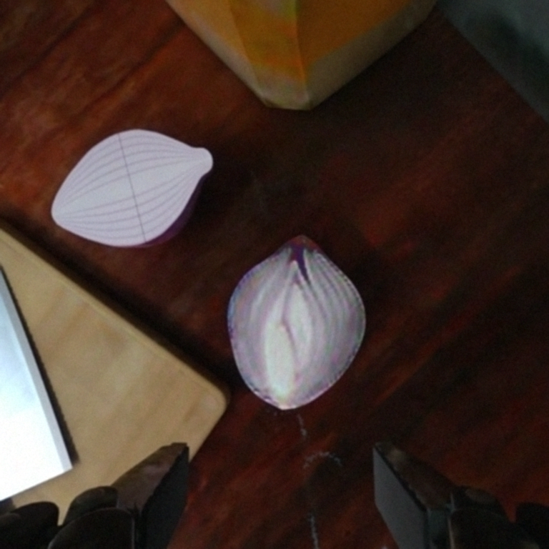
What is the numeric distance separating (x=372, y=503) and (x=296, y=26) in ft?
0.98

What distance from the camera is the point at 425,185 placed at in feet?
0.72

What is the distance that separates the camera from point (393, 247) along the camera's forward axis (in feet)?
0.71

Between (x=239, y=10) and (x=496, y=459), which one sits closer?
(x=239, y=10)

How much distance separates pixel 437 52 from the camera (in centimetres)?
22.5

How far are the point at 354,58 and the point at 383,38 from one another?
0.03m

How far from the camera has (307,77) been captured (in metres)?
0.20

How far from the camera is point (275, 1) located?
0.478 ft

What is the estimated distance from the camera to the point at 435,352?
212 millimetres

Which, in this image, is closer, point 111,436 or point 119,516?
point 119,516

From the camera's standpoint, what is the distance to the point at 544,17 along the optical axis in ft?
0.67

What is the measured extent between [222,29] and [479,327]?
258 mm

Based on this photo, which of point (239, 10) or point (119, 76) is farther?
point (119, 76)

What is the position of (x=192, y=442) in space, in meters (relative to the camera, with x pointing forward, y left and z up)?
(0.196, 0.053, -0.109)

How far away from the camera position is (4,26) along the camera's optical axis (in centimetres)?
24.0

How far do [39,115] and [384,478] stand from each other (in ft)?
1.04

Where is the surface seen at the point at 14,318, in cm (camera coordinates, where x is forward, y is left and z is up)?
(20.4, 17.6, -3.0)
